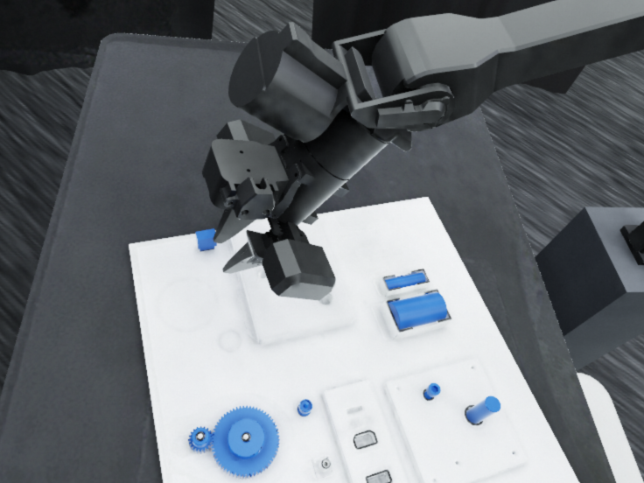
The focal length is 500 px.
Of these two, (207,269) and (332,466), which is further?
(207,269)

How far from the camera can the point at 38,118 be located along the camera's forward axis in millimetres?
1607

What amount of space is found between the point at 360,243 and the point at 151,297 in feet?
0.822

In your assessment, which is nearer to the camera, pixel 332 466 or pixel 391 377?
pixel 332 466

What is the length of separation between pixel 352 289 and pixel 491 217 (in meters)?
0.240

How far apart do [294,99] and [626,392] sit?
1.487 m

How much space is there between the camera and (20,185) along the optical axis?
4.773 feet

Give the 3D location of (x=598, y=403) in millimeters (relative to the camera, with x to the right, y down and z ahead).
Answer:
(626, 369, 1127)

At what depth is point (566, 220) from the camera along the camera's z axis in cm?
175.4

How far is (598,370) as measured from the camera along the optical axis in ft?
4.713

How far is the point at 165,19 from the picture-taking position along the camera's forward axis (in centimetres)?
167.1

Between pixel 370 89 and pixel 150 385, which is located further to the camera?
pixel 150 385

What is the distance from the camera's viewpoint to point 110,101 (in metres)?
0.680

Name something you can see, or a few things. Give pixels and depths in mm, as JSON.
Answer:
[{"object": "blue gear", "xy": [230, 425], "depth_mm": 455}, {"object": "thick blue cylinder", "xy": [413, 314], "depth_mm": 531}]

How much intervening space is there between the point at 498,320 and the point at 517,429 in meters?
0.127

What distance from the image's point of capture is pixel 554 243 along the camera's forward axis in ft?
2.593

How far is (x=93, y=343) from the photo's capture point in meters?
0.492

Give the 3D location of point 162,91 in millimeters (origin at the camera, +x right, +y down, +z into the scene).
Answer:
(-227, -213, 708)
